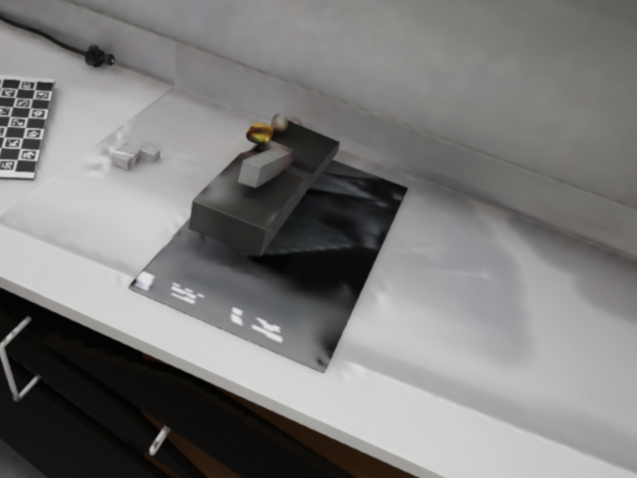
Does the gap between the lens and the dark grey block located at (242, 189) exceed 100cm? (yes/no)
no
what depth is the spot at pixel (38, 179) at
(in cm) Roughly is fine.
98
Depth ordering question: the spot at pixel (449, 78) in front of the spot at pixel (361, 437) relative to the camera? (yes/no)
no
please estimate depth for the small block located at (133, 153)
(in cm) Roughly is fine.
104
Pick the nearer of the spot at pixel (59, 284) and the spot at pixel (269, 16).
spot at pixel (59, 284)
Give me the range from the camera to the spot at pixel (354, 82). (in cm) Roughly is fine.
115
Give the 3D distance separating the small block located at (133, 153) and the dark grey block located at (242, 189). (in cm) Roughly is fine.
30
